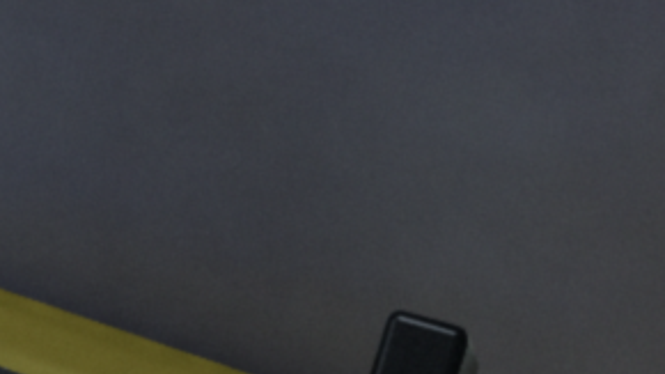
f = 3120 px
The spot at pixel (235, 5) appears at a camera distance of 1.092 m.
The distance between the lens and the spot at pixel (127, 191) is 1.171 m.
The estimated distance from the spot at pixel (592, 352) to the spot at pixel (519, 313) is 0.030 m.
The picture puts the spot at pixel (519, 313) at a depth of 1.141 m.
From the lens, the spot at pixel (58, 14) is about 1.124 m away.
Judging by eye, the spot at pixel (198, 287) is 1.191 m from the camera.
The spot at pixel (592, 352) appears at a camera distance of 1.140 m.
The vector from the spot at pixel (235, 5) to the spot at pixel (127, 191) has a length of 0.111 m.
